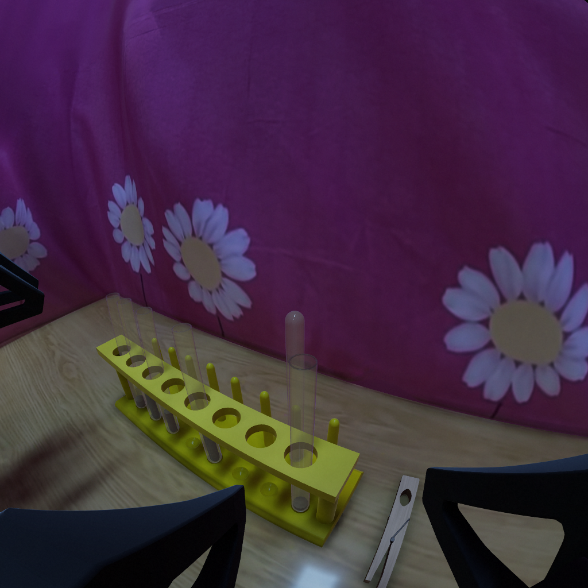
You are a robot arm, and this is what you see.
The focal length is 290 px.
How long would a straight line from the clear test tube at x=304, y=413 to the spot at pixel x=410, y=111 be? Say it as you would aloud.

twenty-six centimetres

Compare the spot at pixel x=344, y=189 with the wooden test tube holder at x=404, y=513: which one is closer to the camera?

the wooden test tube holder at x=404, y=513

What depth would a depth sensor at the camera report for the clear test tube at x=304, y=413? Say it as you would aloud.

fifteen centimetres

